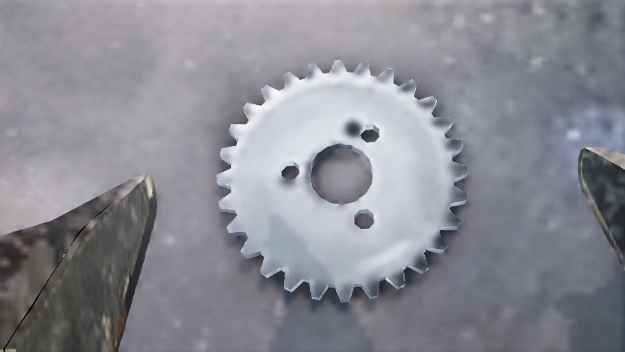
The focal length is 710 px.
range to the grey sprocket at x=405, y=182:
177 mm
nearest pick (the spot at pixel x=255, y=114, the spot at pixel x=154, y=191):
the spot at pixel x=154, y=191
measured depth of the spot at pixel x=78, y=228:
98 mm
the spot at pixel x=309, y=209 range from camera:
177 mm
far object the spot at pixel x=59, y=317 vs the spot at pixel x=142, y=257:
the spot at pixel x=142, y=257
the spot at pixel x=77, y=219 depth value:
103 mm
